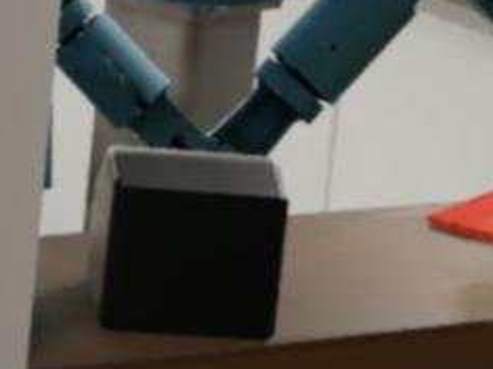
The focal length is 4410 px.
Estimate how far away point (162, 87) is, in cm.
417.3
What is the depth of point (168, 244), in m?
3.392
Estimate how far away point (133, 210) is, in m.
3.382
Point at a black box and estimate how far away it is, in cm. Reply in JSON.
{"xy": [175, 242], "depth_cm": 339.2}
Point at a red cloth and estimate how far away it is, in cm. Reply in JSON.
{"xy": [468, 216], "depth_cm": 384.7}
